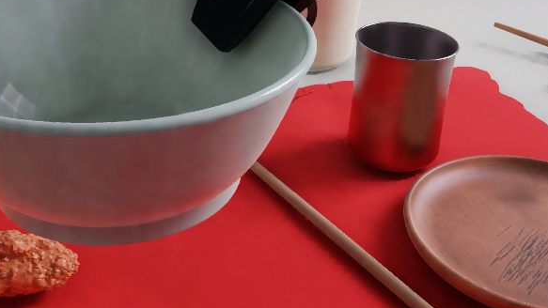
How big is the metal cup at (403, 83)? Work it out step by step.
True size ≈ 10.1 cm
Endpoints: (396, 171), (409, 22)
Apparent size = √((409 − 396)² + (171 − 22)²) = 150 px
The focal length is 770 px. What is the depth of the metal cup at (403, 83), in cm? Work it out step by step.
Depth = focal length × true size / apparent size = 770 × 10.1 / 150 = 51.8 cm
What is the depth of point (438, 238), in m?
0.426
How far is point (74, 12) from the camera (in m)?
0.292
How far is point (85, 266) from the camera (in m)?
0.387
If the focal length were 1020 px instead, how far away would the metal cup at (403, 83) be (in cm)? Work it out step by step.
Depth = focal length × true size / apparent size = 1020 × 10.1 / 150 = 68.7 cm
